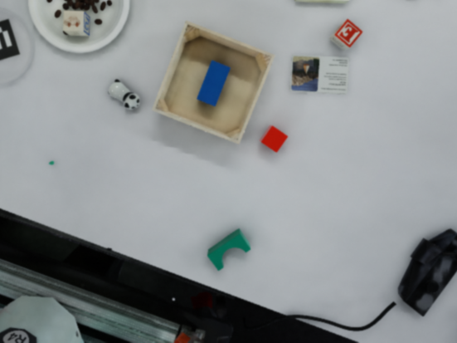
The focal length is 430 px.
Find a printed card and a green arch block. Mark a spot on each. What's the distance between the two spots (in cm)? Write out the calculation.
Printed card: pixel (332, 71), depth ~ 64.2 cm
Green arch block: pixel (220, 248), depth ~ 63.9 cm
Offset across the image ~ 31.4 cm
Depth offset = 64.2 - 63.9 = 0.3 cm
Total distance = sqrt(offset across the image**2 + depth offset**2) = sqrt(31.4**2 + 0.3**2) = 31.4 cm
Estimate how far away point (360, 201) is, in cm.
65.9
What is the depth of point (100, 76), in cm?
65.5
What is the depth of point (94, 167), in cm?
66.7
